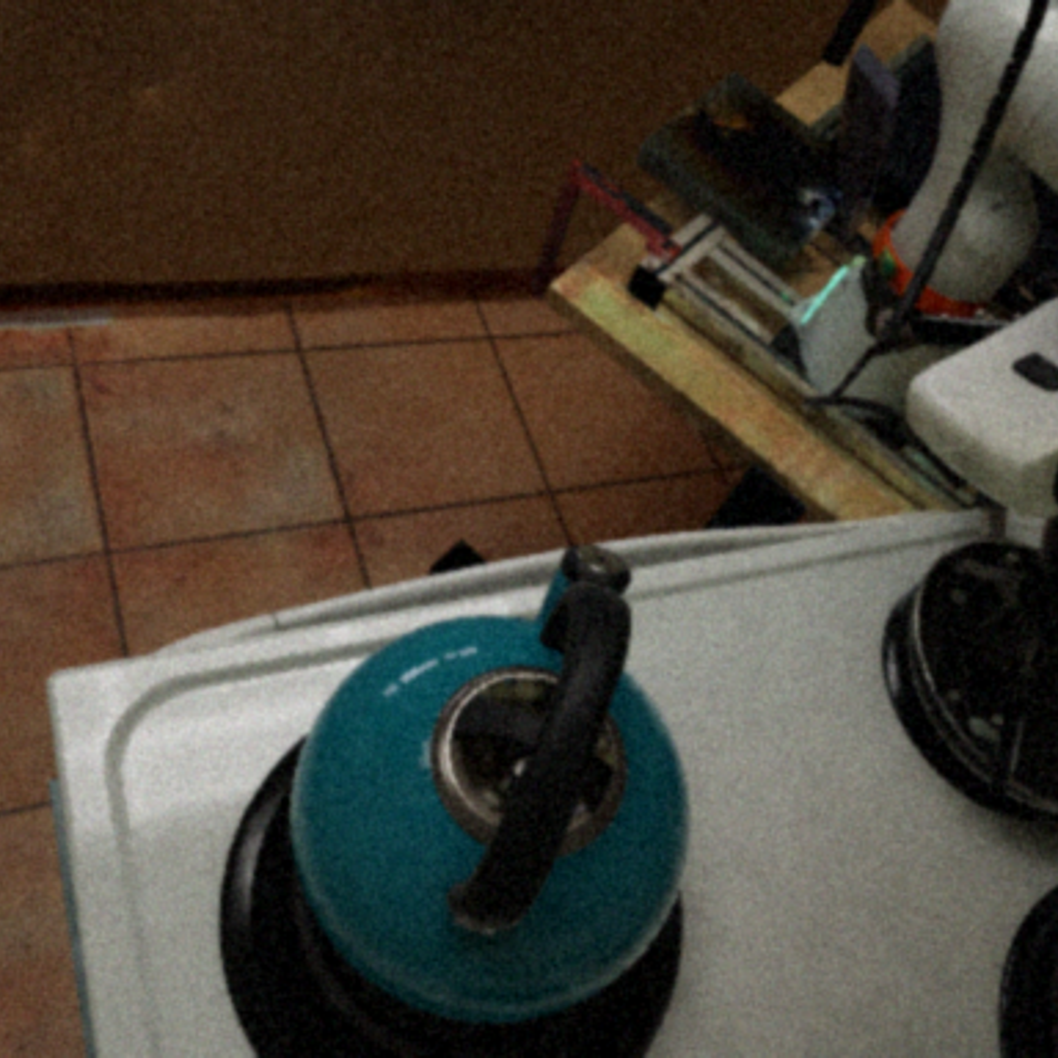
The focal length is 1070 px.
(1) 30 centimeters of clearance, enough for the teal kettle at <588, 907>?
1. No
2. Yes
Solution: 2
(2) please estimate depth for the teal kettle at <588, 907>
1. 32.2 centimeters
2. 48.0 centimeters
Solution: 2
